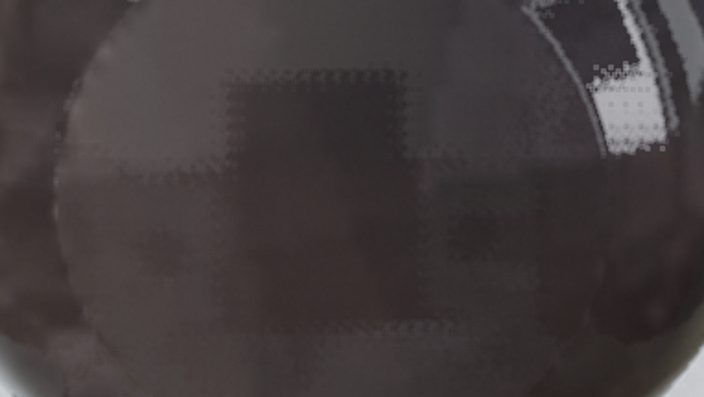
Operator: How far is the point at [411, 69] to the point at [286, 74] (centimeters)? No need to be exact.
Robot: 1 centimetre
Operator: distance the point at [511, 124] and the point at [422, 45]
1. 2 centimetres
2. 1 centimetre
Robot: 2
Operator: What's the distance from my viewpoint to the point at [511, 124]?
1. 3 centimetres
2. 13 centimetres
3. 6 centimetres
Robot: 2
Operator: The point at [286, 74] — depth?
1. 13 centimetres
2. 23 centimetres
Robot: 1
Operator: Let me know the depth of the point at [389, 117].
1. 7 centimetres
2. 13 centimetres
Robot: 2
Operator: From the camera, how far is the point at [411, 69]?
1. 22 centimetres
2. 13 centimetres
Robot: 2
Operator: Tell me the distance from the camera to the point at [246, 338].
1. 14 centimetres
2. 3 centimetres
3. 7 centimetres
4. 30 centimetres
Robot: 1
